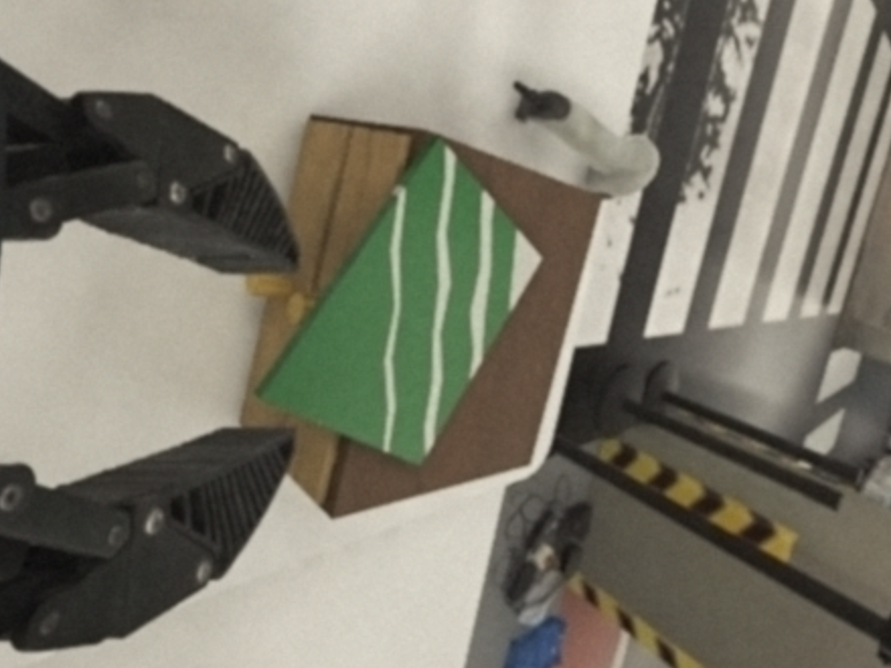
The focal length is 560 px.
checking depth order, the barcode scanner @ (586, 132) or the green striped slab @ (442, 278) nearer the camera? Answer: the green striped slab
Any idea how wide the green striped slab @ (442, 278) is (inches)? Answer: 5.9 inches
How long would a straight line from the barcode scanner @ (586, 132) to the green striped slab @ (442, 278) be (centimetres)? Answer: 24.3 centimetres
